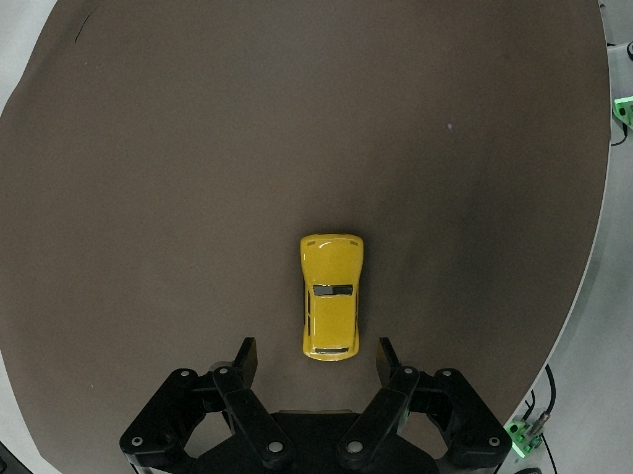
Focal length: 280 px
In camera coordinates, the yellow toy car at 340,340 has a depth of 0.199 meters.
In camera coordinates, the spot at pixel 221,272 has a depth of 0.228 meters.
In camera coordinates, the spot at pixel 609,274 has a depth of 0.543 meters.
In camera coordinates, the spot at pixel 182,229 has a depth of 0.223 meters.
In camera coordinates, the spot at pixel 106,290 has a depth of 0.230 meters.
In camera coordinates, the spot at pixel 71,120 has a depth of 0.205 meters.
